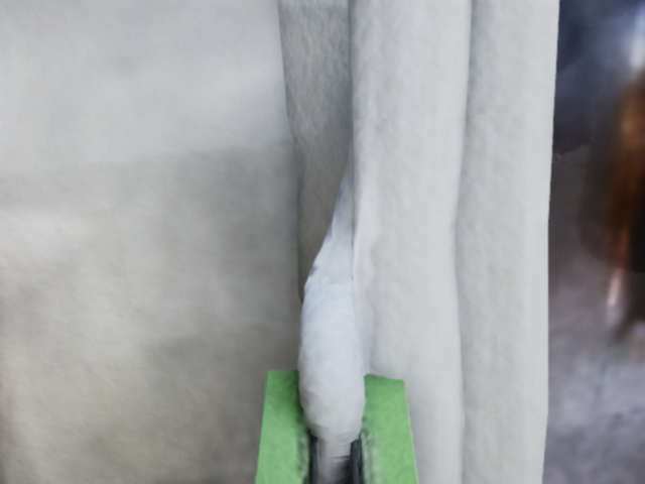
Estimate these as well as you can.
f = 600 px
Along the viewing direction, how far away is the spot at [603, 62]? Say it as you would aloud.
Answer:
one hundred eighty-seven millimetres
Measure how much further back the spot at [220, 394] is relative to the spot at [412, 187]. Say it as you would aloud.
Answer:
seventy-eight millimetres
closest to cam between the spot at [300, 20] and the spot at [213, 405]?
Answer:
the spot at [300, 20]
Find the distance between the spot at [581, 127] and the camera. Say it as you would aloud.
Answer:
one hundred ninety-two millimetres
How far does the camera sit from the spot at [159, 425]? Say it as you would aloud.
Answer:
one hundred sixty-seven millimetres
